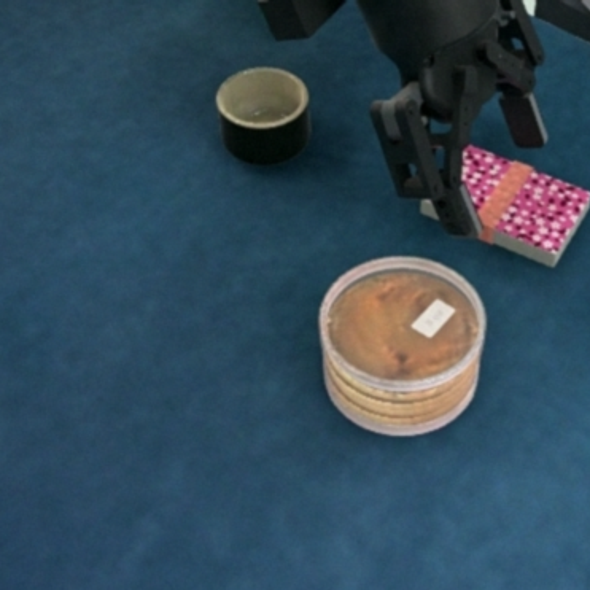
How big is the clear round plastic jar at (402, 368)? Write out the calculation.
True size ≈ 9.8 cm
Opposite edges: (402, 256), (402, 435)
Size in pixels = 435 − 256 = 179 px
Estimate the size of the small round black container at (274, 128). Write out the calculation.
True size ≈ 6.6 cm
Opposite edges: (259, 68), (268, 165)
Size in pixels = √((268 − 259)² + (165 − 68)²) = 97 px
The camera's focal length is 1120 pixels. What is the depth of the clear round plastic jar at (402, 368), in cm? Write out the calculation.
Depth = focal length × true size ÷ size in pixels = 1120 × 9.8 ÷ 179 = 61.3 cm
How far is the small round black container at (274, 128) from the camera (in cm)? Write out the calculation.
Depth = focal length × true size ÷ size in pixels = 1120 × 6.6 ÷ 97 = 76.2 cm
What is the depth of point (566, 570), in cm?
55.7
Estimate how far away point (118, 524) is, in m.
0.562
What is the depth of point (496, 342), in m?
0.645
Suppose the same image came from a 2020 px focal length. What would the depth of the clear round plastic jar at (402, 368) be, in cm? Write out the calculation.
Depth = focal length × true size ÷ size in pixels = 2020 × 9.8 ÷ 179 = 110.6 cm
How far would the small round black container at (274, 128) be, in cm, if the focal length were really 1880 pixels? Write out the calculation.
Depth = focal length × true size ÷ size in pixels = 1880 × 6.6 ÷ 97 = 127.9 cm
